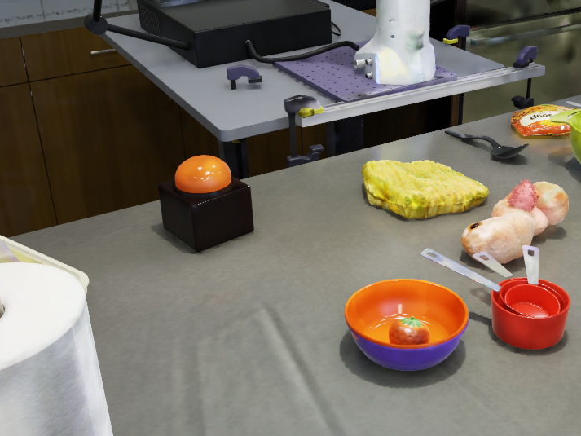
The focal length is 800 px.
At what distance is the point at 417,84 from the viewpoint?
163.5 centimetres

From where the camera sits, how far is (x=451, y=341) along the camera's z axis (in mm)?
849

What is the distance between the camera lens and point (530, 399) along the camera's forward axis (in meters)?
0.823

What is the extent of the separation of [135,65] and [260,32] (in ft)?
1.091

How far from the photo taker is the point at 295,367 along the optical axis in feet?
2.944

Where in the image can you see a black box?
(205, 190)

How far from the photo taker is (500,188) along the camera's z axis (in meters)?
1.293

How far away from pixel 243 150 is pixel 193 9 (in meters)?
0.617

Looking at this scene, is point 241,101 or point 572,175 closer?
point 572,175

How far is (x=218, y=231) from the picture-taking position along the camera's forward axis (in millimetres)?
1155

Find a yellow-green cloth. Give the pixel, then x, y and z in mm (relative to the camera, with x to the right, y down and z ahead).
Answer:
(441,193), at (230, -37, 1204)

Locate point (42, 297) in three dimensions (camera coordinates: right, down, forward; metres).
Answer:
(-0.197, 0.063, 0.645)

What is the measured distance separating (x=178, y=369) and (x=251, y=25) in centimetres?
116.9

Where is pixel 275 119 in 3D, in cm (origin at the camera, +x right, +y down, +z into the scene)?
(-2.8, -19.3, 156.0)

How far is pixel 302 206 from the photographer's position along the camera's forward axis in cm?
127.1

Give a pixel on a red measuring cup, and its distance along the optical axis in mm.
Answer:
(517,328), 887 mm

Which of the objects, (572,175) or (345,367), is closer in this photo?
(345,367)

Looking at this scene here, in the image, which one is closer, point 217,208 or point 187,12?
point 217,208

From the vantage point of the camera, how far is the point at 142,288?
107.0 cm

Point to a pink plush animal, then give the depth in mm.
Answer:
[512, 226], 1035 mm

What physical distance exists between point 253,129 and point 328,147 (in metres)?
0.326
